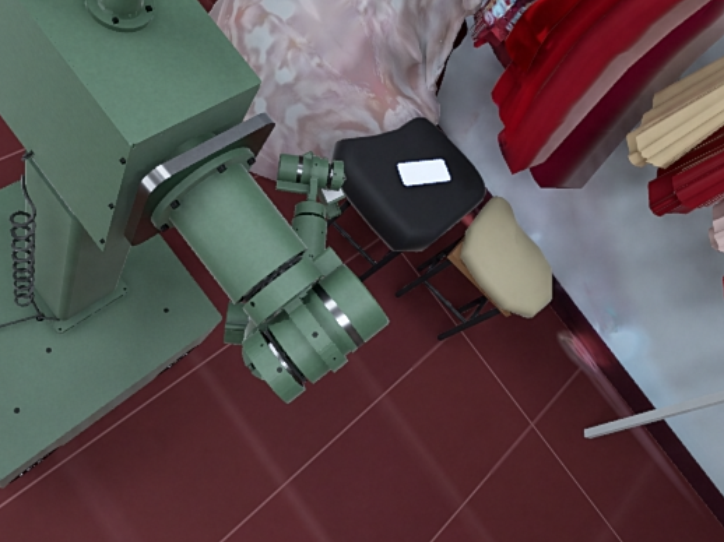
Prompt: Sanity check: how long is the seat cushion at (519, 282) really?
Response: 1.0 ft.

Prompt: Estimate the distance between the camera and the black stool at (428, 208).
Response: 5.7 ft.

